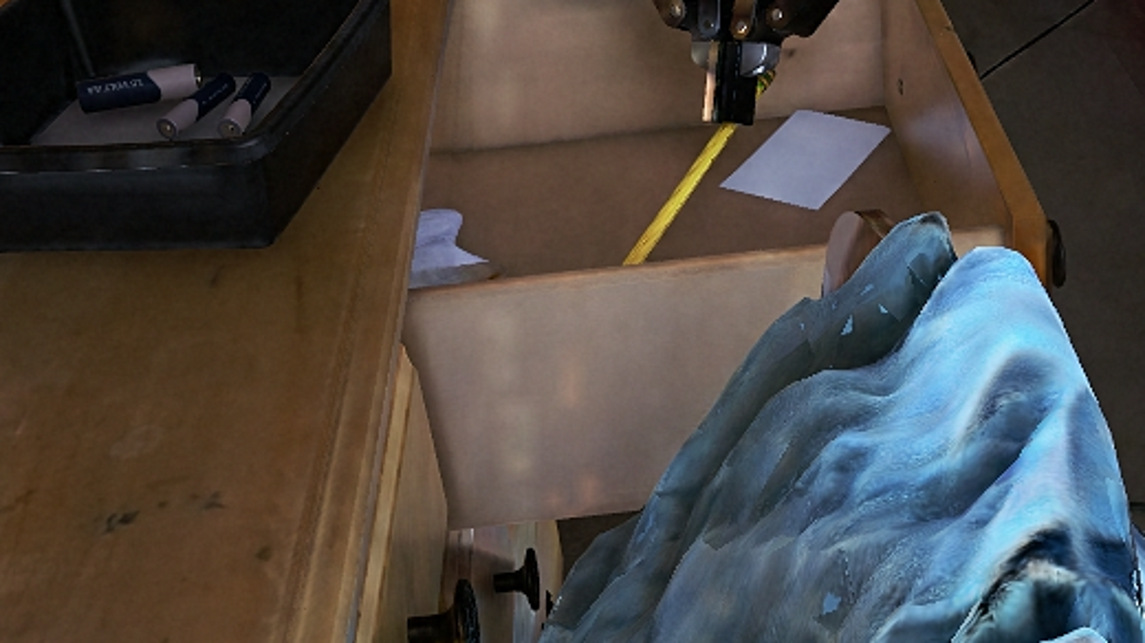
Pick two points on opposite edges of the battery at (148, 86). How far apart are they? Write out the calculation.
Real size ≈ 5.2 cm
Edges: (77, 98), (202, 78)
Size in pixels = sqrt((202 - 77)^2 + (98 - 78)^2) = 127 px
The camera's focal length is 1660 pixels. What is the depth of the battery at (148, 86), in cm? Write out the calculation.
Distance = focal length * real size / size in pixels = 1660 * 5.2 / 127 = 68.0 cm
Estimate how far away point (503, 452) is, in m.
0.70
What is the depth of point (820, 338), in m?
0.47
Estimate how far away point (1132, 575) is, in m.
0.32
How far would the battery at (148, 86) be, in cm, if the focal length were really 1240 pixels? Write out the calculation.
Distance = focal length * real size / size in pixels = 1240 * 5.2 / 127 = 50.8 cm
